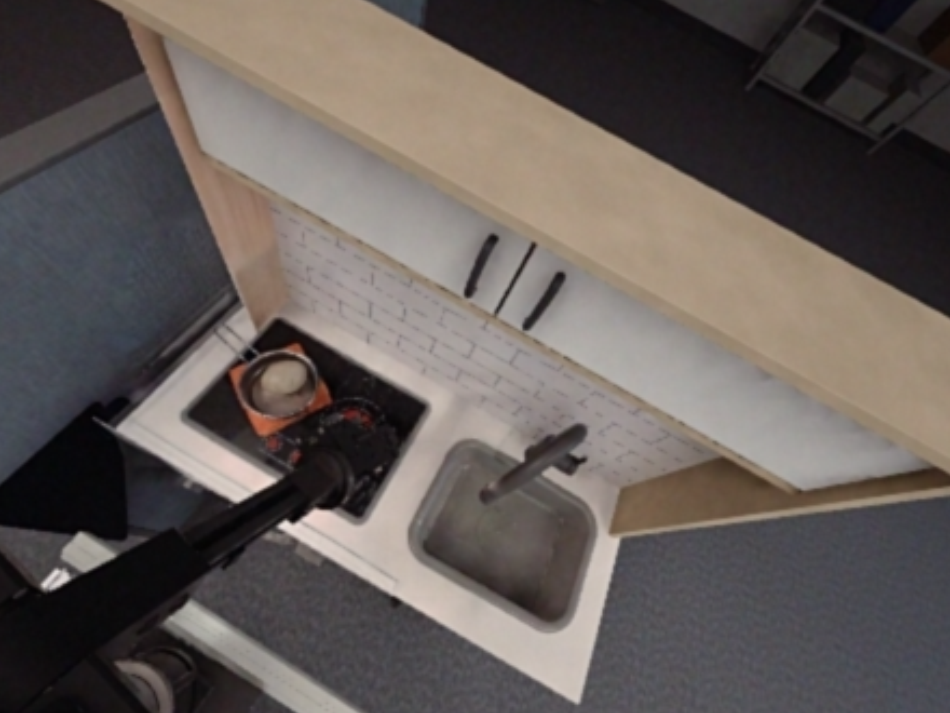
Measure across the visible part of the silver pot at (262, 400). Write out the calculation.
True size: about 8.3 cm
Edge pixels: (247, 408), (268, 352)
Size in the image = sqrt((268 - 247)^2 + (408 - 352)^2) = 60 px
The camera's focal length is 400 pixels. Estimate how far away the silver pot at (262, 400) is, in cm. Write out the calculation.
Distance from the camera = focal length * true size / size in the image = 400 * 8.3 / 60 = 55.3 cm
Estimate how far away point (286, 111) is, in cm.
27.8
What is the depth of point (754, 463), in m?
0.34
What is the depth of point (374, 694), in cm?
94.4
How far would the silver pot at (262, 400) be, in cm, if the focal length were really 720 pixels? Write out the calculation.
Distance from the camera = focal length * true size / size in the image = 720 * 8.3 / 60 = 99.6 cm
